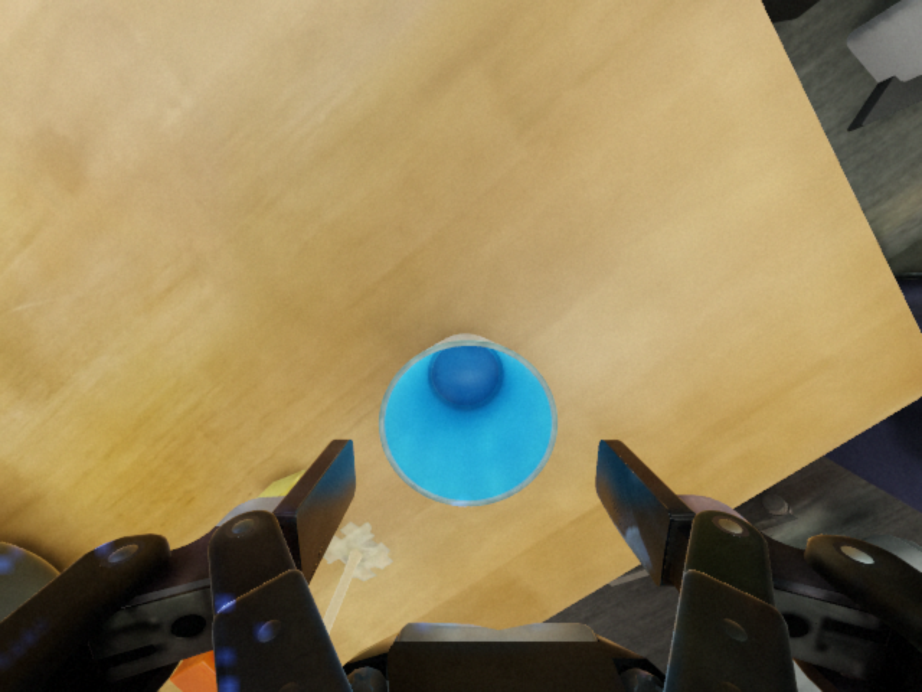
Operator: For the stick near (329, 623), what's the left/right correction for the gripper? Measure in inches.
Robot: 3.5 left
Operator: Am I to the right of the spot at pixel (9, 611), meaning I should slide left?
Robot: Yes
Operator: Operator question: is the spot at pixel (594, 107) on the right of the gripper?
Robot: Yes
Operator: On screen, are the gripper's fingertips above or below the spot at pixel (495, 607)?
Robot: Above
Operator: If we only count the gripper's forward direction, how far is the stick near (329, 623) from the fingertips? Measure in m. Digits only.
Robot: 0.048
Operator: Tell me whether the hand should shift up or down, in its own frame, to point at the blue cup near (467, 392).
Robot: down
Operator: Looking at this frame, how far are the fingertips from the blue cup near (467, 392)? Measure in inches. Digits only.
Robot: 3.7
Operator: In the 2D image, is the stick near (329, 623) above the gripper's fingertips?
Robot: No
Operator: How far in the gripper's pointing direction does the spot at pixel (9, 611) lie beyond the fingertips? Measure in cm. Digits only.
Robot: 5.3
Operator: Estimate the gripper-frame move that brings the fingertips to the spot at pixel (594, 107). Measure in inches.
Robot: 2.9 right, then 6.5 up, then 3.7 forward
